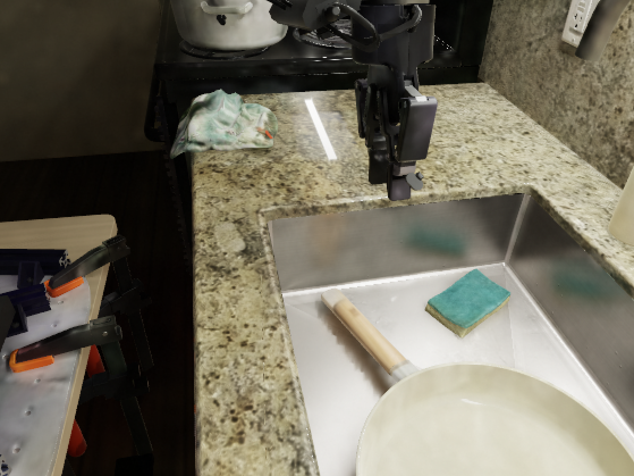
1. How much farther into the scene does the dish cloth at pixel 210,126 lie than the cream pan at pixel 501,444 in metres?
around 0.247 meters
2. How much farther into the scene does the spot at 134,470 lie than the spot at 267,163 in metres?
around 0.392 meters
3. How much farther into the scene does the green sponge at pixel 476,293 lie than the spot at 521,466 in metres?
around 0.197 meters
4. How much farther into the scene does the spot at 471,61 lie than the spot at 396,359 in metres?
around 0.443 meters
5. Need depth of the spot at 597,155 from the camera. Give it in metres.
around 0.761 meters
6. Tell me how far into the scene the spot at 397,452 sits, measured from the camera. Give it in metres.
around 0.559 meters
